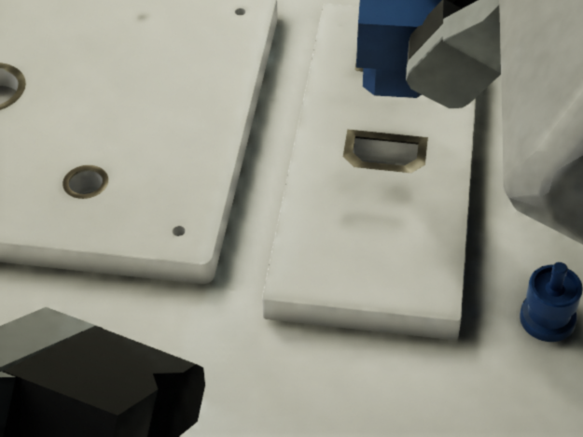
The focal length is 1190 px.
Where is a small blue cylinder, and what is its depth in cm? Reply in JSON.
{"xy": [547, 321], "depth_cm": 30.0}
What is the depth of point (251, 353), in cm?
29.9
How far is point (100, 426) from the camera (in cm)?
8.4
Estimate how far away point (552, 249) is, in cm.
32.4
